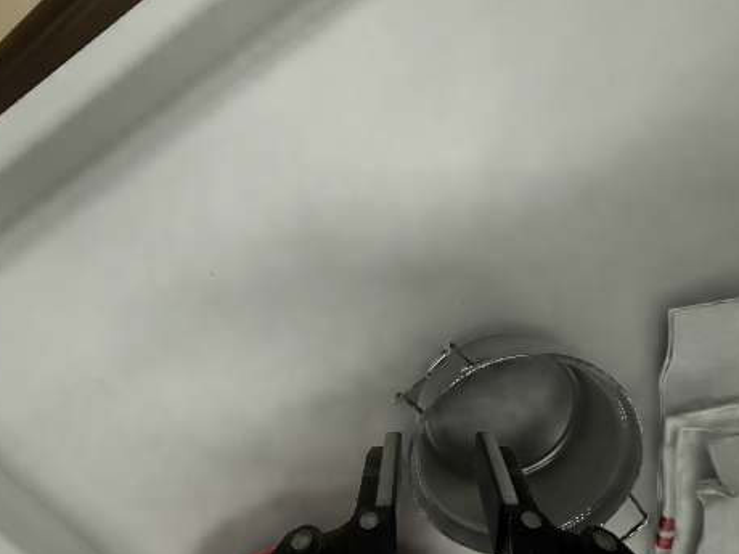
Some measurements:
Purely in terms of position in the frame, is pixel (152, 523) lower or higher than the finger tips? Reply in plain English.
In the frame, pixel (152, 523) appears lower than the finger tips.
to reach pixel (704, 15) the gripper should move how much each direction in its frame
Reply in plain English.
You'd move 0.110 m to the right, 0.180 m up and 0.037 m forward.
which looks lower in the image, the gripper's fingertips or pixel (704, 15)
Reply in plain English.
The gripper's fingertips are lower in the image.
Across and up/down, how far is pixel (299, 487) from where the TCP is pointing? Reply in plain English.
0.074 m to the left and 0.050 m down should do it.
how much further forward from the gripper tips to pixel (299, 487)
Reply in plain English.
I'd say 0.030 m.
